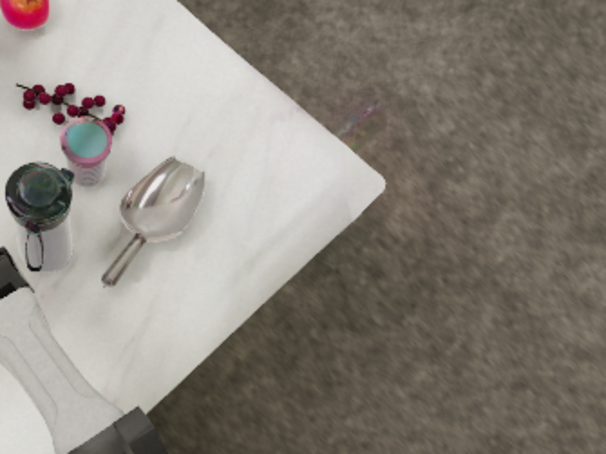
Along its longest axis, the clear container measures 0.15 meters.
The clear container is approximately 0.07 meters in width.
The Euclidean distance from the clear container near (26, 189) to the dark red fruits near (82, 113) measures 0.29 meters.
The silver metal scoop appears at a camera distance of 1.21 meters.
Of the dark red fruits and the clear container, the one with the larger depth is the dark red fruits.
